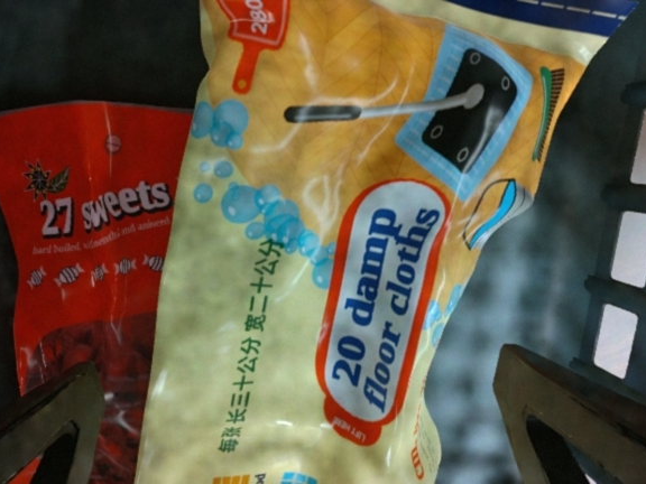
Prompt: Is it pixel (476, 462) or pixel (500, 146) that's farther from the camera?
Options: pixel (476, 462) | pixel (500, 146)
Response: pixel (476, 462)

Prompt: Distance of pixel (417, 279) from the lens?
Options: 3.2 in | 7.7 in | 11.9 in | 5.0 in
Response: 5.0 in

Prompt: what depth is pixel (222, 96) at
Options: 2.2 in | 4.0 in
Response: 4.0 in

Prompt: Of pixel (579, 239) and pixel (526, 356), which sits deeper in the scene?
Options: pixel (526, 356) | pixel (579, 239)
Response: pixel (579, 239)

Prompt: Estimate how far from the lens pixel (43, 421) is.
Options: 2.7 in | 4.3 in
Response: 2.7 in

